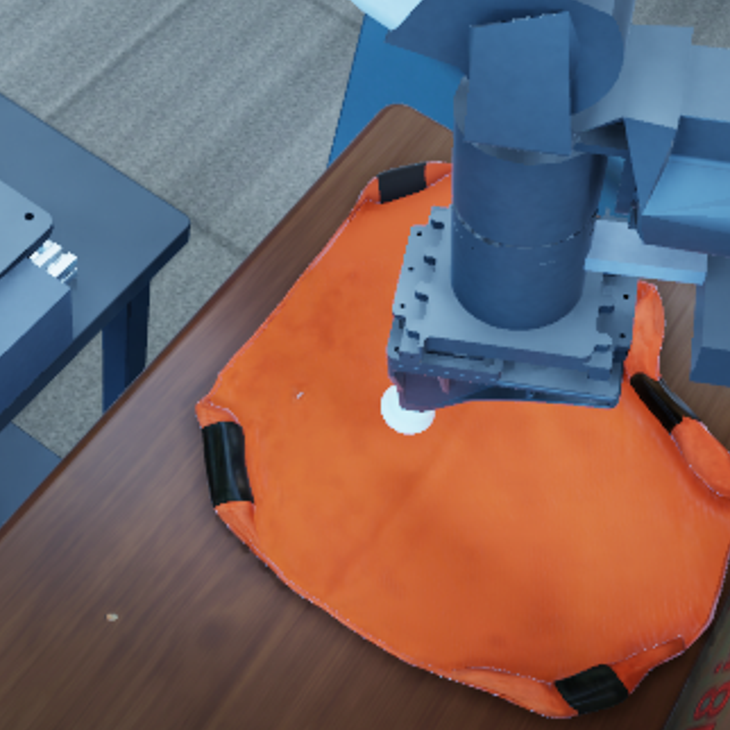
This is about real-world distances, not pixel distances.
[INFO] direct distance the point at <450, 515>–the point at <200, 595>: 145 mm
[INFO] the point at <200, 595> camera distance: 601 mm
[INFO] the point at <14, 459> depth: 1267 mm
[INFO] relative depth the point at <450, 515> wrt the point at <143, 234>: -143 mm
